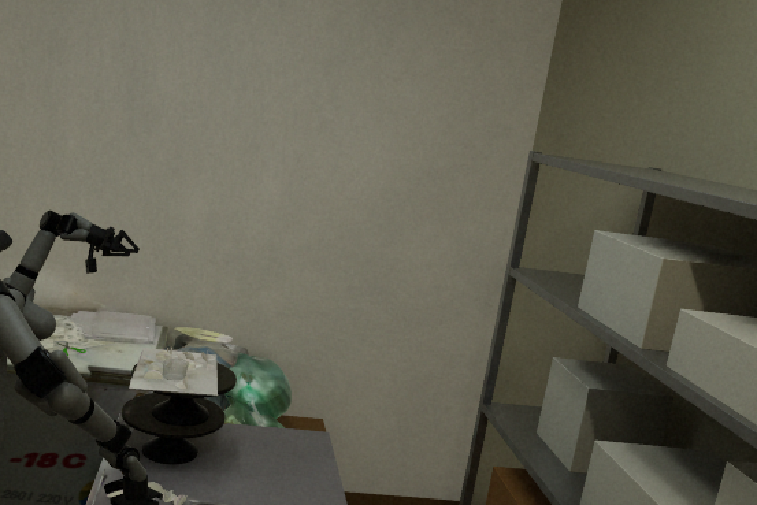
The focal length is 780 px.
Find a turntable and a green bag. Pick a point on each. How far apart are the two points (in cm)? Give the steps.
Turntable: at (181, 415), depth: about 225.0 cm
Green bag: at (270, 396), depth: about 304.4 cm
Gap across the image: about 21.9 cm
Depth gap = 304.4 - 225.0 = 79.4 cm
Total distance = sqrt(gap across the image^2 + depth gap^2) = sqrt(21.9^2 + 79.4^2) = 82.4 cm
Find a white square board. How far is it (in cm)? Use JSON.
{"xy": [196, 378], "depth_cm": 223.8}
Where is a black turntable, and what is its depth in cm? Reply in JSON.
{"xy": [134, 415], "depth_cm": 225.9}
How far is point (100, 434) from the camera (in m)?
1.692
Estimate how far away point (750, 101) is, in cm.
200.4
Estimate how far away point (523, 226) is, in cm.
235.3
